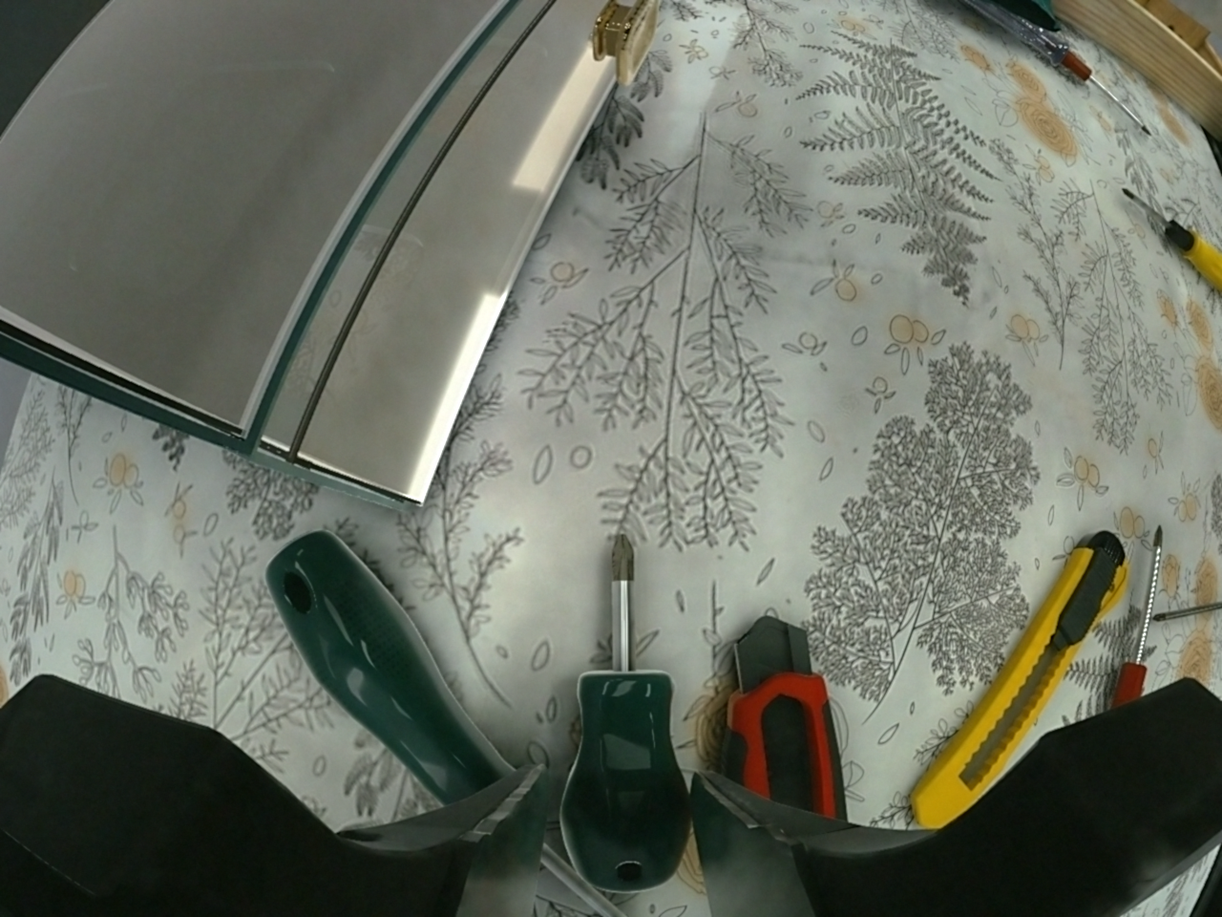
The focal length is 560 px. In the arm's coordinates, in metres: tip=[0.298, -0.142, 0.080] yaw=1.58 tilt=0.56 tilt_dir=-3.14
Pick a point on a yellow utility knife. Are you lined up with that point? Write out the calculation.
Yellow utility knife: at (1017, 709)
Where the gripper would land: (619, 755)
Offset right in the image: about 0.138 m
Offset up in the image: about -0.010 m (measured in the arm's xy plane; from this camera angle, the point appears above the landing spot)
Image right, in the arm's axes = (cos(yaw), sin(yaw)) = (cos(1.58), sin(1.58)) = (-0.009, 1.000)
Image up, in the arm's axes = (-sin(yaw), cos(yaw)) = (-1.000, -0.009)
Move = offset right * image right + offset up * image up = 0.138 * (-0.009, 1.000) + (-0.010) * (-1.000, -0.009) = (0.009, 0.138) m
New position = tip + move = (0.298, -0.142) + (0.009, 0.138) = (0.307, -0.004) m
Length of the move = sqrt(0.009^2 + 0.138^2) = 0.138 m
Lined up (within 0.02 m)? 0.138 >= 0.02, so no
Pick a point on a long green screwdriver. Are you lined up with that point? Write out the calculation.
Long green screwdriver: at (443, 743)
Where the gripper would land: (619, 755)
Offset right in the image: about -0.045 m
Offset up in the image: about -0.001 m
Image right, in the arm's axes = (cos(yaw), sin(yaw)) = (cos(1.58), sin(1.58)) = (-0.009, 1.000)
Image up, in the arm's axes = (-sin(yaw), cos(yaw)) = (-1.000, -0.009)
Move = offset right * image right + offset up * image up = -0.045 * (-0.009, 1.000) + (-0.001) * (-1.000, -0.009) = (0.001, -0.045) m
New position = tip + move = (0.298, -0.142) + (0.001, -0.045) = (0.299, -0.187) m
Length of the move = sqrt(0.001^2 + (-0.045)^2) = 0.045 m
Lined up (within 0.02 m)? 0.045 >= 0.02, so no
